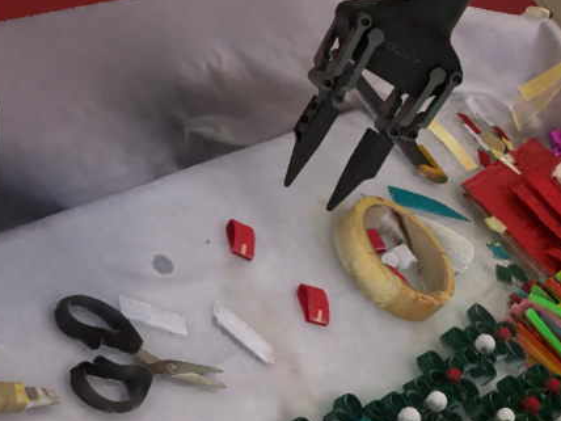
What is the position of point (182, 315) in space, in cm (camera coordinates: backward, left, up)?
(-102.4, 5.7, -6.1)

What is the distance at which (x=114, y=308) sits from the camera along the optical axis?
97.3 centimetres

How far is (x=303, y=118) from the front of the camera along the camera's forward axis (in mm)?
1115

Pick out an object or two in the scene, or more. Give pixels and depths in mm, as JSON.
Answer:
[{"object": "black handled scissors", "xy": [112, 371], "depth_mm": 939}, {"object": "yellow tape roll", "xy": [424, 303], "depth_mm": 1178}]

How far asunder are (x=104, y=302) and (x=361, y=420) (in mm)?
181

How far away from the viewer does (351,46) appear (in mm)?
1093

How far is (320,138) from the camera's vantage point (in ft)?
3.655

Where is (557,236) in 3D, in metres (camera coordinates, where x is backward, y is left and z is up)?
(-1.392, -0.219, -0.021)

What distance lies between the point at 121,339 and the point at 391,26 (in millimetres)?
283

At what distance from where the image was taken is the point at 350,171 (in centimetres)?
114.0

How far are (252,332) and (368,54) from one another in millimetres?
190

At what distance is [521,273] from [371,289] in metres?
0.207

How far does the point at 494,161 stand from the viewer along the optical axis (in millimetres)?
1418

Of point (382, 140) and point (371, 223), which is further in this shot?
point (371, 223)

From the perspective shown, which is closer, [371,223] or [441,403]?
[441,403]

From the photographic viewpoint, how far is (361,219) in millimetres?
1190

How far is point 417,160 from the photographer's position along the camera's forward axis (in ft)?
4.380
